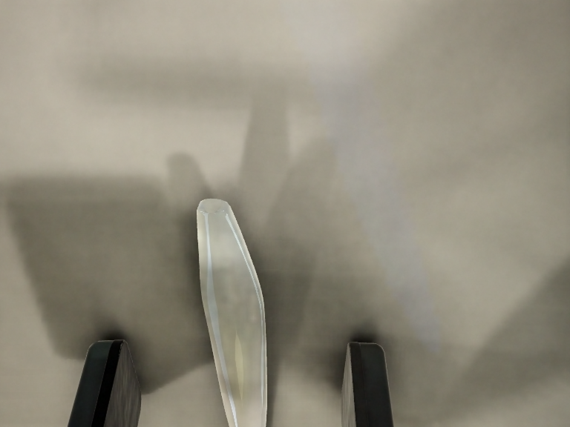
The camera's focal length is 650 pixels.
**Question:** Looking at this photo, is pixel (x=254, y=419) or pixel (x=65, y=12) farther from where the picture was taken?
**Answer:** pixel (x=254, y=419)

**Question:** Who is nearer to the camera, pixel (x=27, y=345) or pixel (x=423, y=3)?
**Answer:** pixel (x=423, y=3)

**Question:** Find the distance between pixel (x=418, y=192) and the camera. (Unit: m) Digits only.
**Answer:** 0.098

**Question:** How far back from the lens is pixel (x=539, y=2) in m? Digits only.
**Answer:** 0.078

**Question:** What's the z-distance of pixel (x=235, y=19) from the camera in m? Digits only.
**Answer:** 0.081

